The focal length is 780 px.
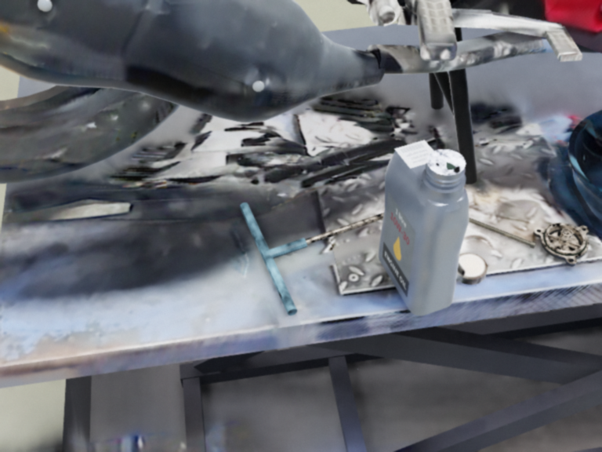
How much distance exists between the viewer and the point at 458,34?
0.950m

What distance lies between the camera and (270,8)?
0.720m

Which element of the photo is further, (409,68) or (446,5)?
(409,68)

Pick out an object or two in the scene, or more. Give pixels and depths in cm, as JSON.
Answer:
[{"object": "grey oil bottle", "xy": [433, 238], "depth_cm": 84.5}, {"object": "round metal cover", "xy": [573, 239], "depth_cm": 102.7}, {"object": "long thin bolt", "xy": [502, 232], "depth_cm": 104.0}]

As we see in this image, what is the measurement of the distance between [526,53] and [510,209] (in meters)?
0.238

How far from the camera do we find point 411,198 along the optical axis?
851 mm

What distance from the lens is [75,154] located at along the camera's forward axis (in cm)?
100.7

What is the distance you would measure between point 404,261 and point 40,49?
1.536 ft

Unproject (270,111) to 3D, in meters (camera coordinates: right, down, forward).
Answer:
(-0.031, -0.116, 0.788)

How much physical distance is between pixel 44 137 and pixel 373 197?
44.7cm

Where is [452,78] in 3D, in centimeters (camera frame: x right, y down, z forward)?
(19.2, -18.6, 99.1)

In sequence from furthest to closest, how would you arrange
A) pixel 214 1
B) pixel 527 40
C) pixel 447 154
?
pixel 527 40
pixel 447 154
pixel 214 1

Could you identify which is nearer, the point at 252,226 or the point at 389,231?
the point at 389,231

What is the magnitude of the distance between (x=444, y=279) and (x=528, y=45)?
291 mm

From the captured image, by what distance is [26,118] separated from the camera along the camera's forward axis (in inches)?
39.08

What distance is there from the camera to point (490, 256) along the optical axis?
102.2cm

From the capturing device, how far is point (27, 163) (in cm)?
100.5

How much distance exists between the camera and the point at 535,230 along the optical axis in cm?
103.4
